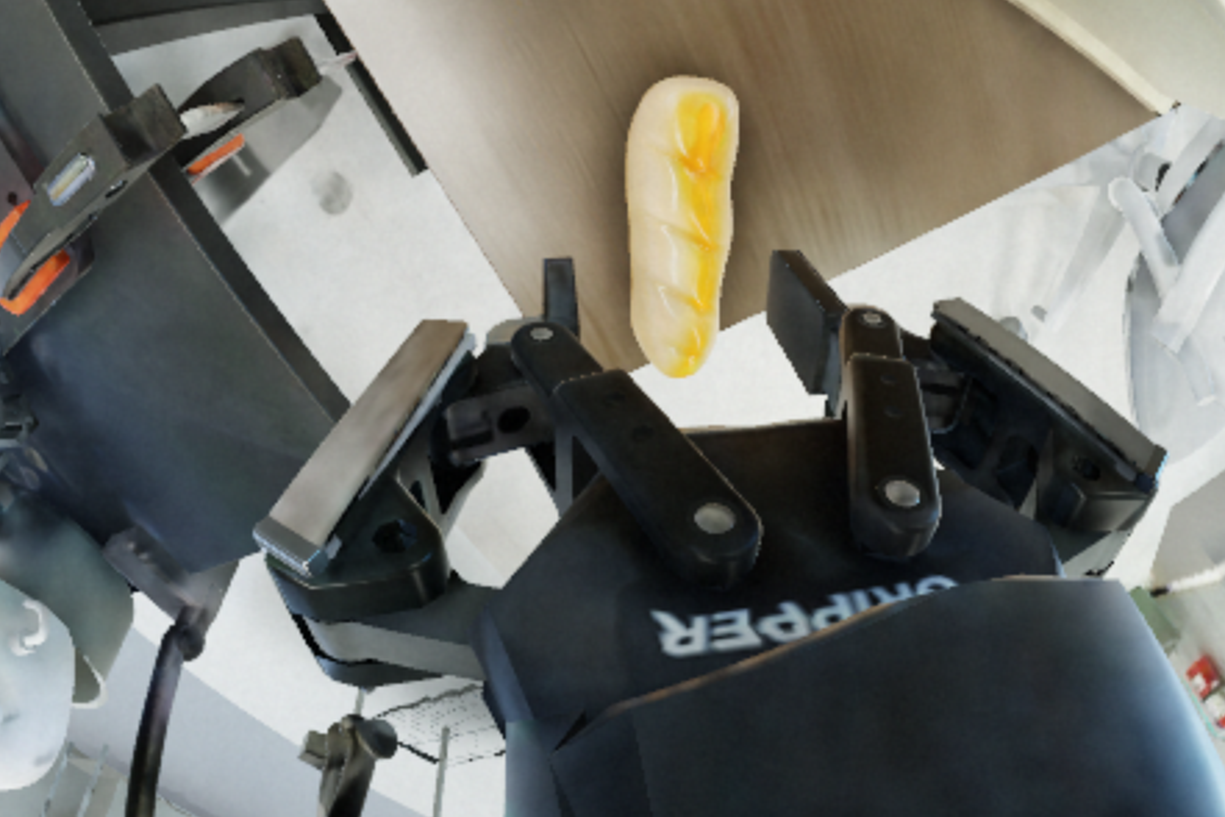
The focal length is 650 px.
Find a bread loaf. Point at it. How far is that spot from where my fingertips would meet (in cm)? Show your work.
Where the fingertips would meet: pixel (671, 279), depth ≈ 16.8 cm
Bread loaf: pixel (670, 245), depth ≈ 19.1 cm
Ahead = object depth − fingertip depth = 19.1 − 16.8 = 2.3 cm
Right of the fingertips ≈ 0.4 cm
Down from the fingertips ≈ -1.2 cm
Distance = √(ahead² + right² + down²) = √(2.3² + 0.4² + (-1.2)²) = 2.6 cm
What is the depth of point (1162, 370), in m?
0.526
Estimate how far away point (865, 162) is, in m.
0.199
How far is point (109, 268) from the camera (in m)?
0.192
